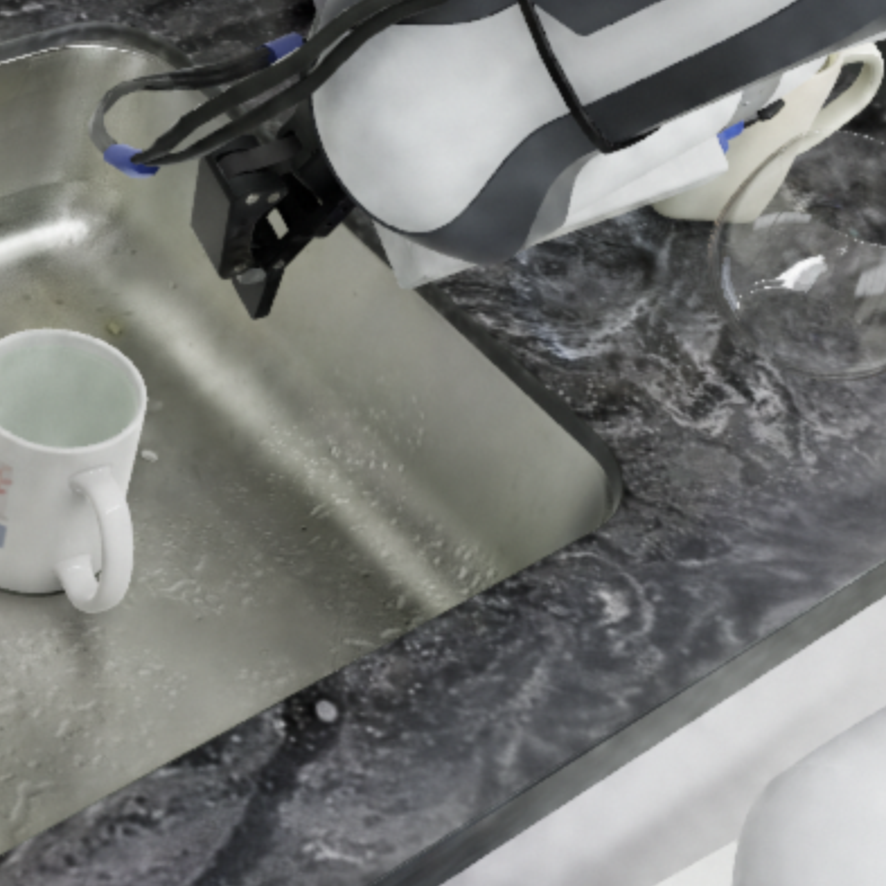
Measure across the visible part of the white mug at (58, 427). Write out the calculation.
True size ≈ 12.6 cm
Edge pixels: (26, 597), (77, 331)
Size in the image = √((77 - 26)² + (597 - 331)²) = 271 px
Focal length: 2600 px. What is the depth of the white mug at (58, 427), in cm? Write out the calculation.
Distance from the camera = focal length · true size / size in the image = 2600 · 12.6 / 271 = 120.9 cm
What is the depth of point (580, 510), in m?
1.22
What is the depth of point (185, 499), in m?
1.29
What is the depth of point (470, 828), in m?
1.01
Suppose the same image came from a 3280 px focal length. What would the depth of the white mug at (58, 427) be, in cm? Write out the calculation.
Distance from the camera = focal length · true size / size in the image = 3280 · 12.6 / 271 = 152.5 cm
